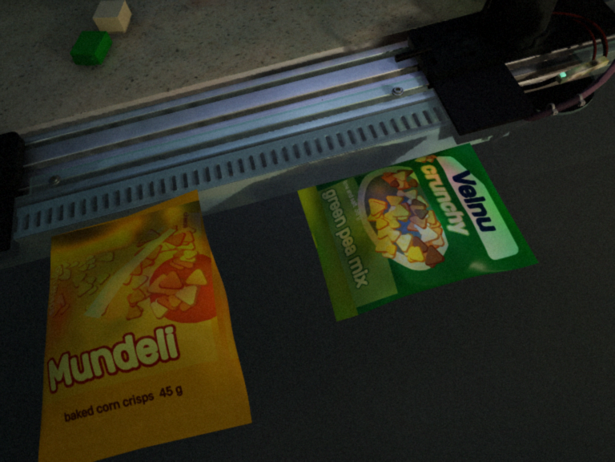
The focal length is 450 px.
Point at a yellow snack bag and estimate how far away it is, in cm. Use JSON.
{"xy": [135, 310], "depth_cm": 33.1}
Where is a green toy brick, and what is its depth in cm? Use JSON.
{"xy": [92, 42], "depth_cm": 51.9}
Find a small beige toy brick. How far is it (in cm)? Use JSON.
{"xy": [116, 12], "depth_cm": 52.9}
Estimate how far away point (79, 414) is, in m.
0.32
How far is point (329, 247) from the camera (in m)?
0.37
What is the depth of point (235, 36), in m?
0.52
